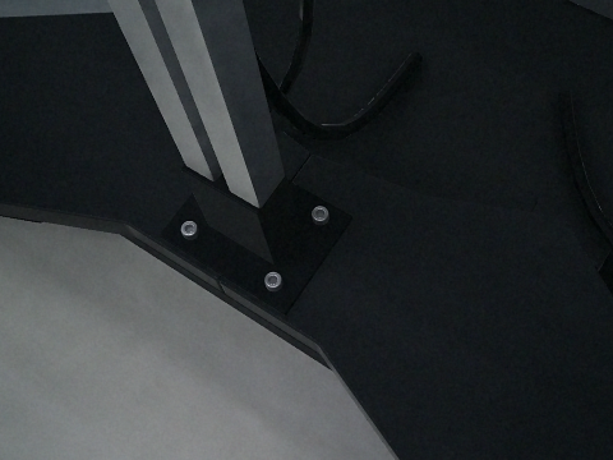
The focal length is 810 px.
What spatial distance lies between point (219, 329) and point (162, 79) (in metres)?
0.177

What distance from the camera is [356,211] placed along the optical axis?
1.297 ft

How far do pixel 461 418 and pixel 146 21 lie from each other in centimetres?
21.5

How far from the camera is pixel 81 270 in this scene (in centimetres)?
43.5

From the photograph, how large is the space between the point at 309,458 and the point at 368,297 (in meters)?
0.084

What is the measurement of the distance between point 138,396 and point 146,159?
0.121 m

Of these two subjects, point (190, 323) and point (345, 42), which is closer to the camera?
point (190, 323)

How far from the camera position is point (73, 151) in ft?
1.389

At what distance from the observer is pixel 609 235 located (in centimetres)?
38.5

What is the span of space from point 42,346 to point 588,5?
13.80 inches

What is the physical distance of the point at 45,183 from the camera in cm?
41.7

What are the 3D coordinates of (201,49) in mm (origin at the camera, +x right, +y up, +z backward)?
(-31, 52, -234)

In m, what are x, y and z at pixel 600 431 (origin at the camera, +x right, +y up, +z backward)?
(0.126, -0.086, -0.344)

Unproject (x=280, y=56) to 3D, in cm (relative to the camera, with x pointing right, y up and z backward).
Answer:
(-1.5, 9.9, -46.2)

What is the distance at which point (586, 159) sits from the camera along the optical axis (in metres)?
0.420

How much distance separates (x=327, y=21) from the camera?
1.541 ft

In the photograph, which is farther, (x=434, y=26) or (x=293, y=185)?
(x=434, y=26)

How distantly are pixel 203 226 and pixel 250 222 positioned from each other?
2.19 inches

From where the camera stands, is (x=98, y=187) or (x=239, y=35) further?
(x=98, y=187)

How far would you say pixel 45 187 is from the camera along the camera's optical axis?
41.6 cm

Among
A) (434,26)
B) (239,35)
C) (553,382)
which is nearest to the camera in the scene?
(239,35)

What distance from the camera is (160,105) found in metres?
0.297

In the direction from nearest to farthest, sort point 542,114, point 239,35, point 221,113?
point 239,35 → point 221,113 → point 542,114
